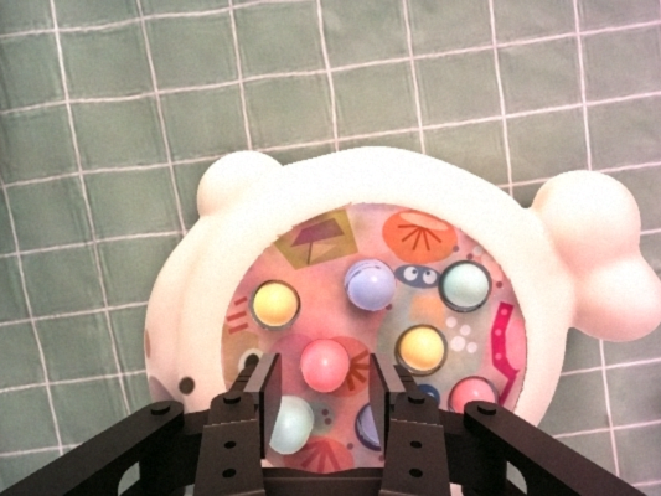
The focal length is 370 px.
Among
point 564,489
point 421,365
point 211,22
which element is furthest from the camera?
point 211,22

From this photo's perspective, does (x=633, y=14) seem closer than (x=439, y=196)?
No

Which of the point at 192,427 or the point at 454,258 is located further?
the point at 454,258

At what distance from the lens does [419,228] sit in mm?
167

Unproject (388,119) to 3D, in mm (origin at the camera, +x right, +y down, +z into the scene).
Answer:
(33, -72, 210)

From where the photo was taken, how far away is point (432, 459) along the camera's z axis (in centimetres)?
7.4

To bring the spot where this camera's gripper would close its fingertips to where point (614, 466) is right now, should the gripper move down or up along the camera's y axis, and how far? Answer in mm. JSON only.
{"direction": "down", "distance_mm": 81}

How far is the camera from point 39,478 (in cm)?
7.5

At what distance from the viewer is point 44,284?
0.212 metres

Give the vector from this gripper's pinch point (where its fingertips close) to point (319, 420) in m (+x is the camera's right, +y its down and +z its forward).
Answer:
(-0.003, 0.028, 0.026)

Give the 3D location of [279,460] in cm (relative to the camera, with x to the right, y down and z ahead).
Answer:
(-2.4, 10.0, 17.5)

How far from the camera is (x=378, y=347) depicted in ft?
0.562

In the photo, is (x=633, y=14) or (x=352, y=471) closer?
(x=352, y=471)

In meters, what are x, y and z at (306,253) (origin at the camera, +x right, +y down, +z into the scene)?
(-0.010, 0.003, 0.167)

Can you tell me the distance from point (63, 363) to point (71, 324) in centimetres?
2.5

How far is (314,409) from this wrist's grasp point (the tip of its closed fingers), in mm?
35

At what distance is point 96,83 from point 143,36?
0.036 m

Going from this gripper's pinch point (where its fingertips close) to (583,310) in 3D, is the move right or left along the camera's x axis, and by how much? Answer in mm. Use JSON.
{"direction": "right", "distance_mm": 123}

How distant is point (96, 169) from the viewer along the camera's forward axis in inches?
8.08

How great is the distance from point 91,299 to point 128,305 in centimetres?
2.1

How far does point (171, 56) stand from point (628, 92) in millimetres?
256

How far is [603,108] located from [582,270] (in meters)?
0.104

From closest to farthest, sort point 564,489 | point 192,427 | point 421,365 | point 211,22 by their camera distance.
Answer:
point 564,489 → point 192,427 → point 421,365 → point 211,22

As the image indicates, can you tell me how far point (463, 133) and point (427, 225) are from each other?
0.252 feet

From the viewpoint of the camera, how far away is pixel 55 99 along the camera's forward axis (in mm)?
202

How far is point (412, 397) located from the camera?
10.7 centimetres

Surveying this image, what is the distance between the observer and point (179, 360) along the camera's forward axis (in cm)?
17.9
